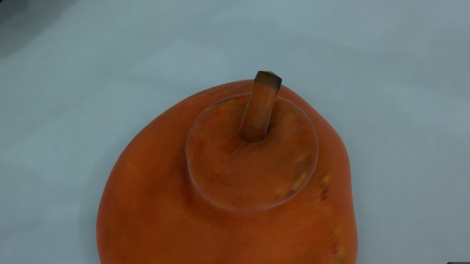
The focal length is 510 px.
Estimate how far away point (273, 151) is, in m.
0.13
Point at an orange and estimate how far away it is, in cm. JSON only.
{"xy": [178, 231], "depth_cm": 14.3}
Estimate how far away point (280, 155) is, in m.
0.13
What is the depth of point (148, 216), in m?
0.15
